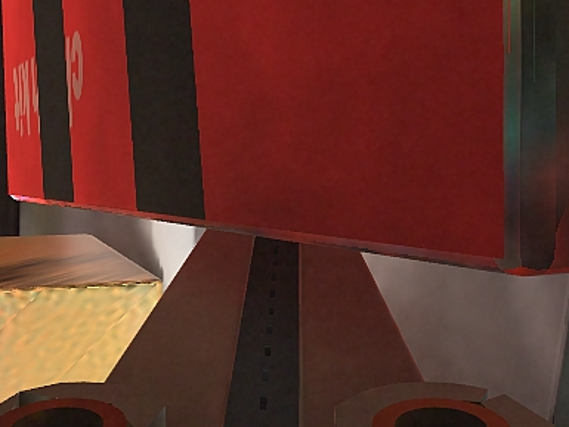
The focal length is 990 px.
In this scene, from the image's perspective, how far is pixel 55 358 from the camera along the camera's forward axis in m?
0.306

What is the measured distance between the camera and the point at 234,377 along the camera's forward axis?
0.207 ft

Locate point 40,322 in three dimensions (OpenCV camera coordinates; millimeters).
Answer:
(-75, 34, 302)

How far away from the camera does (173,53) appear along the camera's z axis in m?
0.072

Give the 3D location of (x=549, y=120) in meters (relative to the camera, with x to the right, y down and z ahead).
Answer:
(0.010, -0.003, 0.037)

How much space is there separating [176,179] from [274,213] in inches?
0.70

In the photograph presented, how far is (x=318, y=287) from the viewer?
0.257ft

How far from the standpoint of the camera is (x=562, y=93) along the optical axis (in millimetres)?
37

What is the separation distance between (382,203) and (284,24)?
0.047 feet

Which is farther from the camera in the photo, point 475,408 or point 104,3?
point 104,3

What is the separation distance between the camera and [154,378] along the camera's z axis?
6.1cm

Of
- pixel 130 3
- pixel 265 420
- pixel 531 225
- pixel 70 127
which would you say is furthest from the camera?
pixel 70 127

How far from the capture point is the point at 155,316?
72 mm

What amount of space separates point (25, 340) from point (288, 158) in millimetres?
262

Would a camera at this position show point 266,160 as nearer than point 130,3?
Yes

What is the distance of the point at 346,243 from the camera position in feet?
0.163

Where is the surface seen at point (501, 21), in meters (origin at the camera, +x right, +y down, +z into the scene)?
(0.008, -0.007, 0.037)

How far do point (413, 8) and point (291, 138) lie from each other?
14mm

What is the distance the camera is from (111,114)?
8.9 cm

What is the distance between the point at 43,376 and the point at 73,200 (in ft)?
0.699

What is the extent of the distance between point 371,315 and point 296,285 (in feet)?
0.036

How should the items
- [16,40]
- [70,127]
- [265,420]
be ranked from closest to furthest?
[265,420] → [70,127] → [16,40]

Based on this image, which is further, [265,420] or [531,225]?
[265,420]
